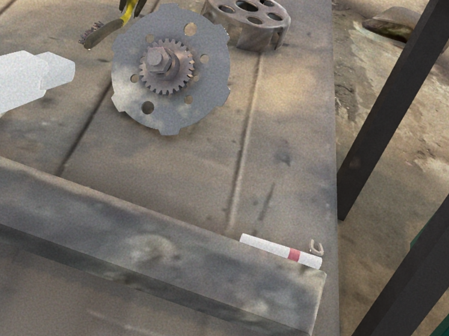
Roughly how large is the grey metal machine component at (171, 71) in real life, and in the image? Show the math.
Actual size ≈ 11.2 cm
Edges: (171, 3), (171, 135)
Size in the image = 135 − 3 = 132 px
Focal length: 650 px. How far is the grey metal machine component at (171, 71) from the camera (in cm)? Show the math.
Depth = focal length × actual size ÷ size in the image = 650 × 11.2 ÷ 132 = 55.2 cm
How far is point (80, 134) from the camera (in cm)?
52.4
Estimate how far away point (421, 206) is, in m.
1.64
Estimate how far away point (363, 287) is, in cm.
133.4
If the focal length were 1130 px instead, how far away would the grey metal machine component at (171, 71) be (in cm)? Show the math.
Depth = focal length × actual size ÷ size in the image = 1130 × 11.2 ÷ 132 = 95.9 cm
